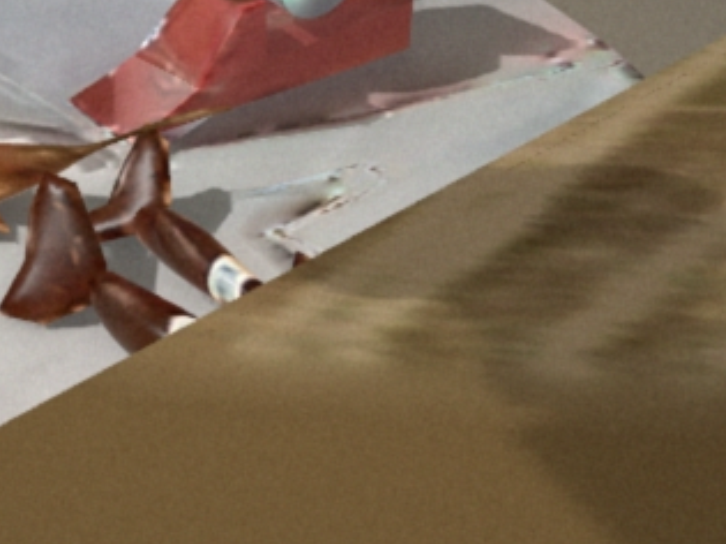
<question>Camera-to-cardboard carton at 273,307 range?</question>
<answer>~0.739 m.</answer>
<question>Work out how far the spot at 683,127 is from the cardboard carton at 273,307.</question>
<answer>~0.186 m.</answer>
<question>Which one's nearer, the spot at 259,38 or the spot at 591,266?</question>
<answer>The spot at 591,266.</answer>
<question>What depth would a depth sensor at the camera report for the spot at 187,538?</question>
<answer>~0.647 m.</answer>
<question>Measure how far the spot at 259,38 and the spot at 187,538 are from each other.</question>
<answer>~0.649 m.</answer>
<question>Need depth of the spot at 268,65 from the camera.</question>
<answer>~1.281 m.</answer>
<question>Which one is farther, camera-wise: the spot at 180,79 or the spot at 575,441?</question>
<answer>The spot at 180,79.</answer>
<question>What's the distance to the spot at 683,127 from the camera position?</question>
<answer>~0.826 m.</answer>
